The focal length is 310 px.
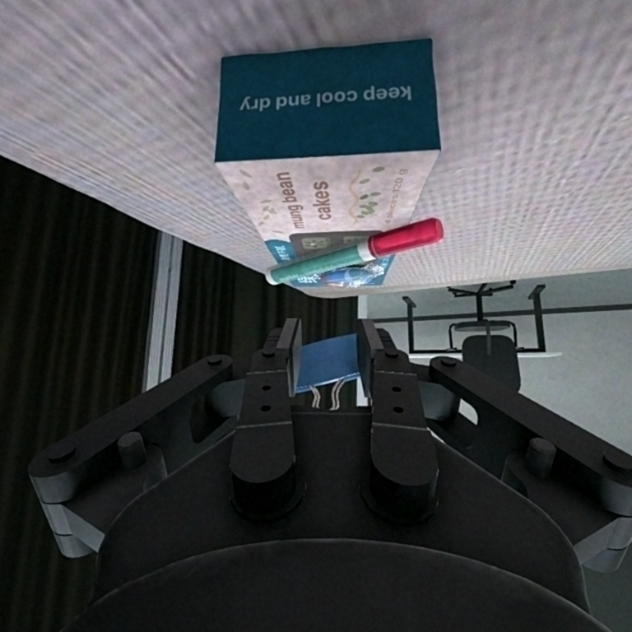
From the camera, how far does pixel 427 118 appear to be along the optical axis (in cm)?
12.6

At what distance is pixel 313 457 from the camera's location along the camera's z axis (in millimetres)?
70

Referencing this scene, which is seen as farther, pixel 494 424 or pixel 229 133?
pixel 229 133

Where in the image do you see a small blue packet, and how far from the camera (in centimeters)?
[350,281], 26.8 centimeters

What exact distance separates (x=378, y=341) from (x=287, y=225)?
9.9 centimetres

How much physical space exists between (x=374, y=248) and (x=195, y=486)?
0.167 m

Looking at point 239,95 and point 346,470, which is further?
point 239,95

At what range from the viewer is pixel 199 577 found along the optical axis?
0.026m

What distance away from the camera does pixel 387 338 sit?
140 millimetres

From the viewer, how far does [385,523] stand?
55mm

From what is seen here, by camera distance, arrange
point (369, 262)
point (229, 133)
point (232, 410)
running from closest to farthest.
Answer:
point (232, 410)
point (229, 133)
point (369, 262)

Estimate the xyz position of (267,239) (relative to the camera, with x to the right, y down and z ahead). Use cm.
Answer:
(-3.3, -5.1, 21.1)

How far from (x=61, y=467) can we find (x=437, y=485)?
78 mm

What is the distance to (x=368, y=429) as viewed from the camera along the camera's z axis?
0.078 meters

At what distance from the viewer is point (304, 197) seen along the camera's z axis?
0.158 metres

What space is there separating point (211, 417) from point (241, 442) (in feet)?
0.178

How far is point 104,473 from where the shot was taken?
73mm

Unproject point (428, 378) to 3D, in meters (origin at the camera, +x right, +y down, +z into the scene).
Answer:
(0.039, 0.021, 0.108)
